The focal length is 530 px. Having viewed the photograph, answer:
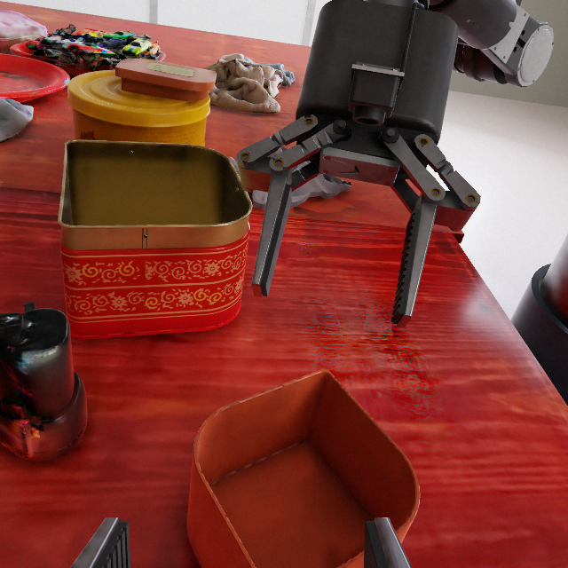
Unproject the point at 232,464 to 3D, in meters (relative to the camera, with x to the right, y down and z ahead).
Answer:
(-0.029, 0.102, 0.299)

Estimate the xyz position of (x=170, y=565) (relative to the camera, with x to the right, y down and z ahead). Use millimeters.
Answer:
(-55, 138, 259)

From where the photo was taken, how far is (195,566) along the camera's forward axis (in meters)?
0.260

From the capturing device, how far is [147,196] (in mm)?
476

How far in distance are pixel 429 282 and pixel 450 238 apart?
0.354 feet

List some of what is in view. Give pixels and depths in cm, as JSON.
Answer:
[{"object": "yellow tub", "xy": [120, 105], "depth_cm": 49.8}, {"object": "beige cloth", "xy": [225, 92], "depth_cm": 83.9}, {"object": "labelled lid", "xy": [181, 86], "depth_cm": 51.6}, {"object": "red tin", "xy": [117, 198], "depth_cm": 46.9}]

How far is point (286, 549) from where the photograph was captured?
0.271 metres

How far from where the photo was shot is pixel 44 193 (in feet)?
1.762

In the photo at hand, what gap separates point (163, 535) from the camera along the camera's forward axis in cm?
27.0

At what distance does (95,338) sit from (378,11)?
287 mm

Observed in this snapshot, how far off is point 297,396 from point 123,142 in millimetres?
271

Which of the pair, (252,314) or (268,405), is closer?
(268,405)

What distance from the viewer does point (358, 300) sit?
0.466 metres

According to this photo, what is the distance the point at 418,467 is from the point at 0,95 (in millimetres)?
661

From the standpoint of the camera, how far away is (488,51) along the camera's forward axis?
58.9 cm

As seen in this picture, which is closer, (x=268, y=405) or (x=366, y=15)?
(x=268, y=405)

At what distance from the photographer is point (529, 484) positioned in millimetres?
332

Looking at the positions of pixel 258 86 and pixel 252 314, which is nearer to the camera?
pixel 252 314
